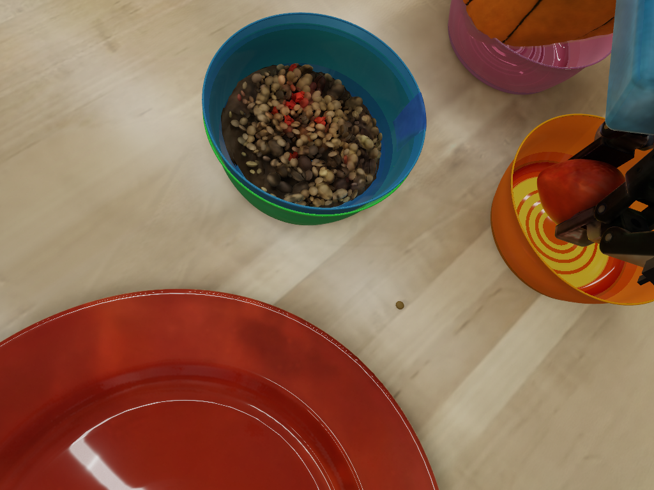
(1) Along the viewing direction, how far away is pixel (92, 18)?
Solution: 0.316m
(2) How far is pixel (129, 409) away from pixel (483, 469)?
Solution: 0.190m
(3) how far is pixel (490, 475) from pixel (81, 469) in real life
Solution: 0.210m
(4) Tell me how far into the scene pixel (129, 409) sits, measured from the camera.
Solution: 0.247m
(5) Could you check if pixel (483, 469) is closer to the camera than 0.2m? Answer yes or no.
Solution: no
